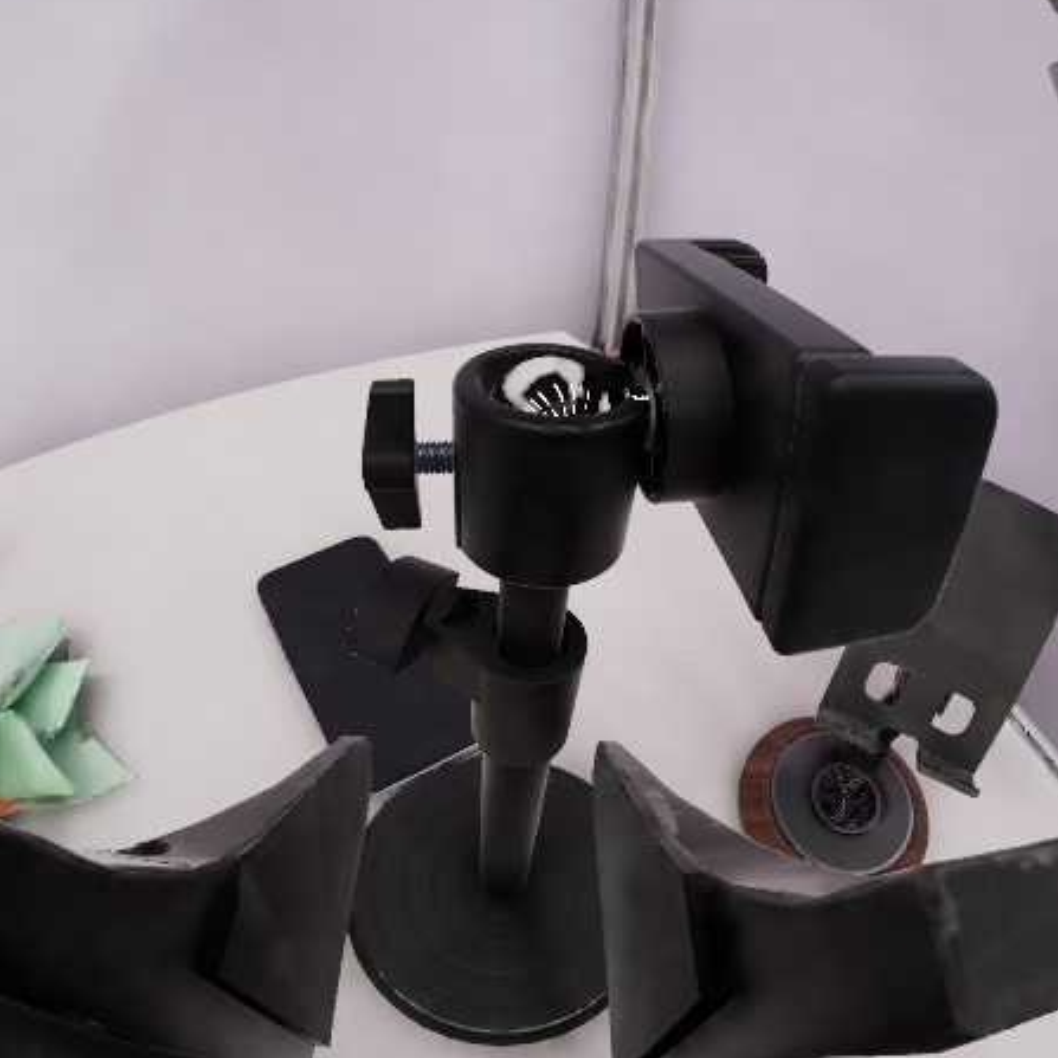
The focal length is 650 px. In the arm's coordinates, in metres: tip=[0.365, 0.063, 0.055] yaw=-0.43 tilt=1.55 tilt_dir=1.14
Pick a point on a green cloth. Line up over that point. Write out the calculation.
Green cloth: at (27, 749)
Spot straight below the gripper: (478, 882)
Gap right in the image ≈ -0.193 m
Gap up in the image ≈ 0.030 m
Image right, in the arm's axes = (cos(yaw), sin(yaw)) = (cos(-0.43), sin(-0.43)) = (0.909, -0.417)
Image up, in the arm's axes = (-sin(yaw), cos(yaw)) = (0.417, 0.909)
Move = gap right × image right + gap up × image up = -0.193 × (0.909, -0.417) + 0.030 × (0.417, 0.909) = (-0.163, 0.108) m
New position = tip + move = (0.365, 0.063) + (-0.163, 0.108) = (0.202, 0.171) m
Length of the move = √((-0.163)² + 0.108²) = 0.196 m
Lined up before the move (within 0.02 m)? 0.196 ≥ 0.02, so no
